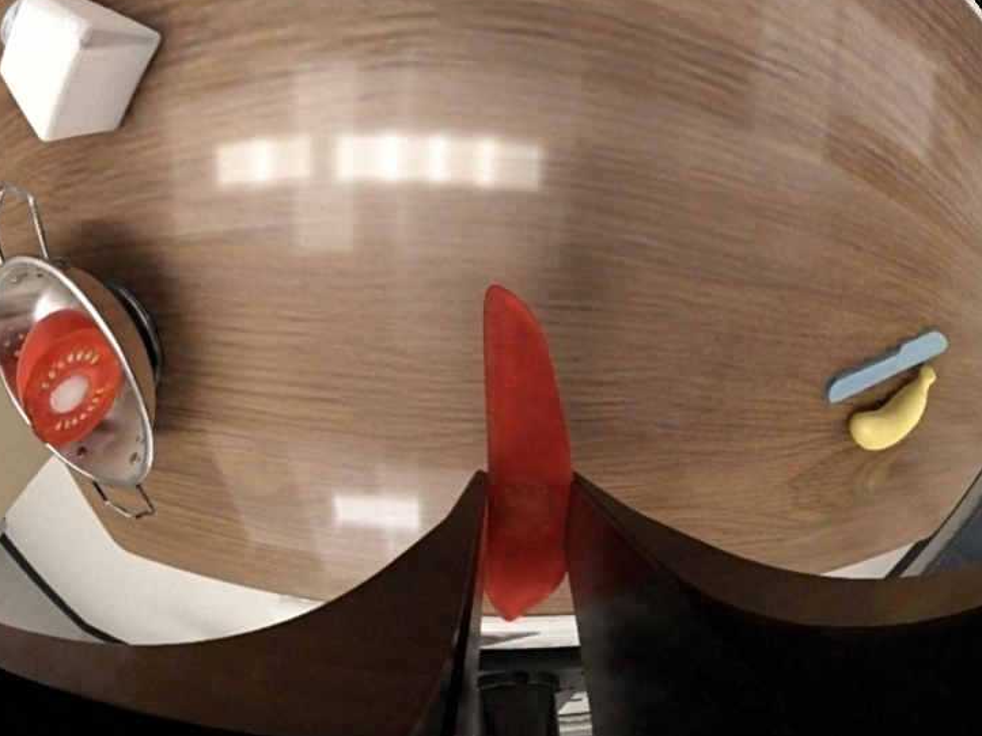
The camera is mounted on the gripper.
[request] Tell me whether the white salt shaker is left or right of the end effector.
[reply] Left, no doubt.
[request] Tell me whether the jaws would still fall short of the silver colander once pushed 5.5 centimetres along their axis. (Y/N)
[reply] N
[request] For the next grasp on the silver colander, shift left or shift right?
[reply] Should be left.
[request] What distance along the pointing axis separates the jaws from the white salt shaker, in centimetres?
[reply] Around 4.2 centimetres to go.
